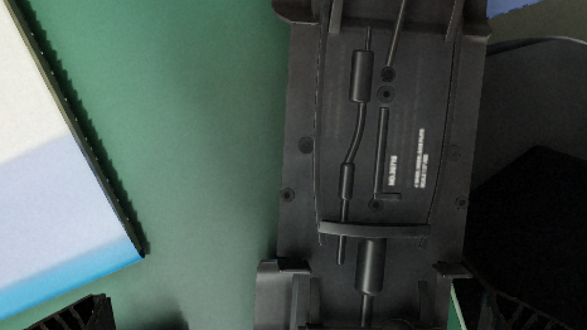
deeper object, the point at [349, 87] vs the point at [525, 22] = The point at [525, 22].
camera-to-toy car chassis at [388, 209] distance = 20 cm.
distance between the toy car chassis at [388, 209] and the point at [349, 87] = 5 cm.
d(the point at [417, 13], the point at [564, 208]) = 40 cm.
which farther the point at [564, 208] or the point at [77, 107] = The point at [564, 208].
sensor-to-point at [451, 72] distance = 19 cm.
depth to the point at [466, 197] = 20 cm.
